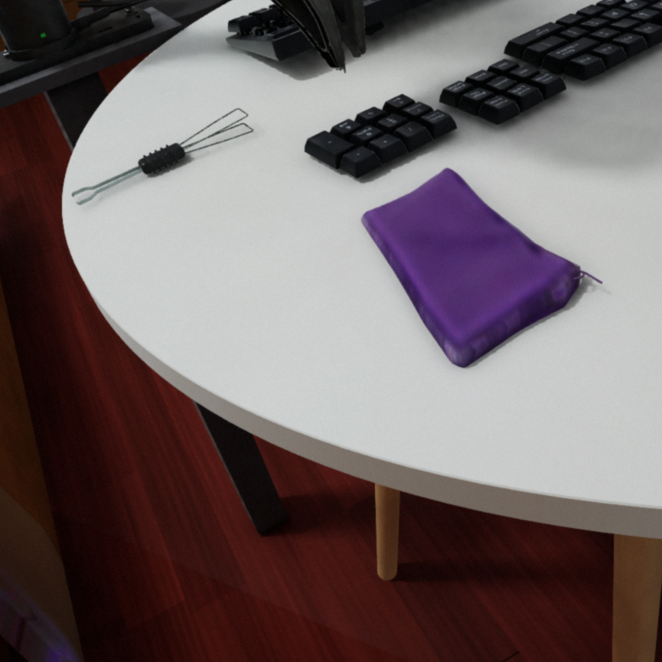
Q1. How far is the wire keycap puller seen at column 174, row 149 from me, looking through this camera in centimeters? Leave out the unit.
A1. 47.4

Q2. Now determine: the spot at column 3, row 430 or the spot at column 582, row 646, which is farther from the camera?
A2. spot at column 3, row 430

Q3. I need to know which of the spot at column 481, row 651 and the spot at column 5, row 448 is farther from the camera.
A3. spot at column 5, row 448

